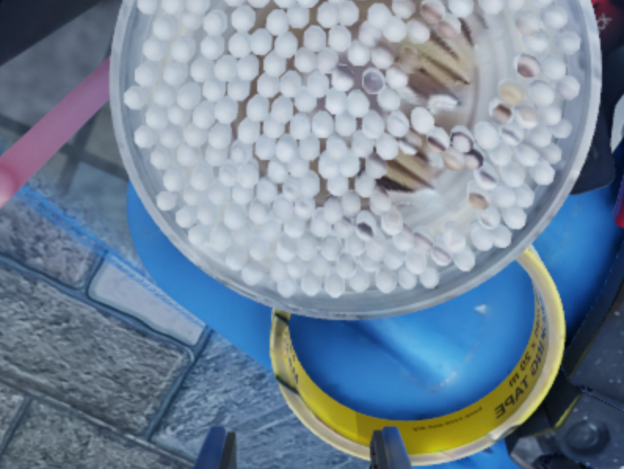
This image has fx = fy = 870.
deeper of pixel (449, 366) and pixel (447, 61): pixel (449, 366)
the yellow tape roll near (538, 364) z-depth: 26.5 cm
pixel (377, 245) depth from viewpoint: 18.7 cm
